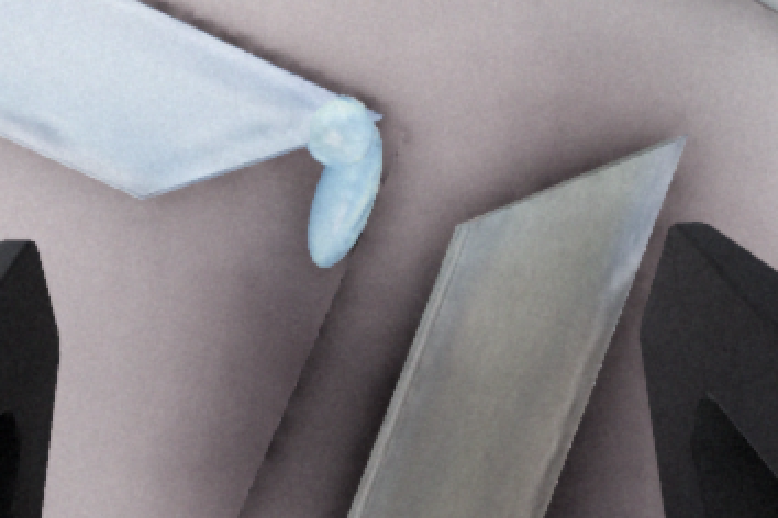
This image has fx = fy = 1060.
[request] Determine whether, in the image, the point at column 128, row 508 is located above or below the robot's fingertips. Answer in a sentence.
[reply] In the image, the point at column 128, row 508 is below the robot's fingertips.
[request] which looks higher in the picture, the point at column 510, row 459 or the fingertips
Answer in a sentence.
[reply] In the picture, the fingertips appear higher than the point at column 510, row 459.
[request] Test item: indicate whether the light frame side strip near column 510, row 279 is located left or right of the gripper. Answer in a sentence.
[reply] To line up with the light frame side strip near column 510, row 279, the gripper must shift right.
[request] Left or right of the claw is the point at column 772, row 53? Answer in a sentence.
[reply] For alignment with the point at column 772, row 53, the direction of travel is right.
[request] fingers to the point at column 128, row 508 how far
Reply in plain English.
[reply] Distance from the fingertips to the point at column 128, row 508: 98 millimeters.
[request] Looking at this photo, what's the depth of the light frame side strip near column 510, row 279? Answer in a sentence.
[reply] The light frame side strip near column 510, row 279 has a depth from the camera of 178 millimeters.
